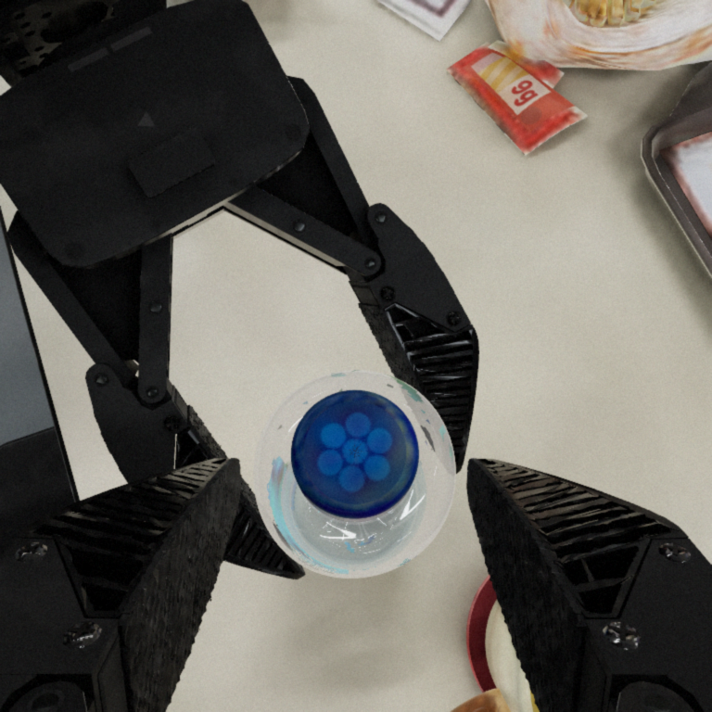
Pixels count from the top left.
Would you say the red packet at pixel (518, 84) or the surface at (18, 586) is farther from the camera?
A. the red packet at pixel (518, 84)
B. the surface at (18, 586)
A. the red packet at pixel (518, 84)
For the surface at (674, 48) and the surface at (146, 532), whose distance to the camera is larger?
A. the surface at (674, 48)
B. the surface at (146, 532)
A. the surface at (674, 48)
Find the distance between the brown serving tray at pixel (698, 113) and the camera.
A. 8.1 inches
B. 16.0 inches
C. 11.4 inches
D. 22.5 inches
B. 16.0 inches
Estimate the camera's range to the surface at (411, 287).
A. 14.3 inches
B. 8.0 inches
B. 8.0 inches
